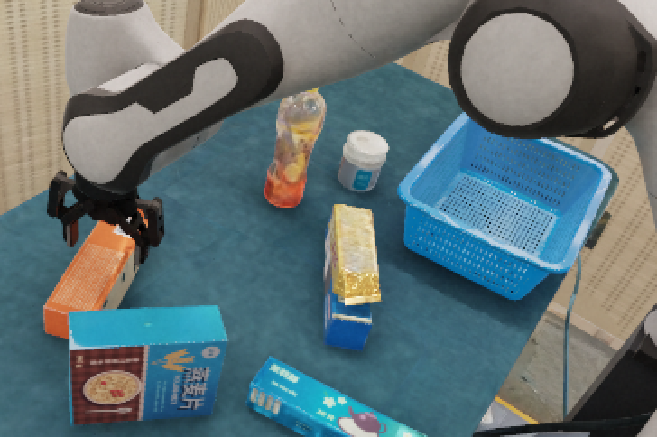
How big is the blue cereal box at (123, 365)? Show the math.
Actual size ≈ 16.5 cm
Edges: (68, 368), (223, 361)
Size in pixels = sqrt((223 - 68)^2 + (368 - 361)^2) = 155 px
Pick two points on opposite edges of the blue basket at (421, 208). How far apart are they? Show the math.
Actual size ≈ 27.1 cm
Edges: (414, 166), (582, 243)
Size in pixels = sqrt((582 - 414)^2 + (243 - 166)^2) = 185 px
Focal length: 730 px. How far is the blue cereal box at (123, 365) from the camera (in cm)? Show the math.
Distance from the camera = focal length * actual size / size in pixels = 730 * 16.5 / 155 = 77.7 cm
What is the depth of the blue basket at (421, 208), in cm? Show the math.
Distance from the camera = focal length * actual size / size in pixels = 730 * 27.1 / 185 = 106.9 cm
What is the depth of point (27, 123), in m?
1.680
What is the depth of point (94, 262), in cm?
95.8
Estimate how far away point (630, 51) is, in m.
0.419
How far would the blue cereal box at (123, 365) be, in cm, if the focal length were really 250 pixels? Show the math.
Distance from the camera = focal length * actual size / size in pixels = 250 * 16.5 / 155 = 26.6 cm
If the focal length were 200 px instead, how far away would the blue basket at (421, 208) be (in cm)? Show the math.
Distance from the camera = focal length * actual size / size in pixels = 200 * 27.1 / 185 = 29.3 cm
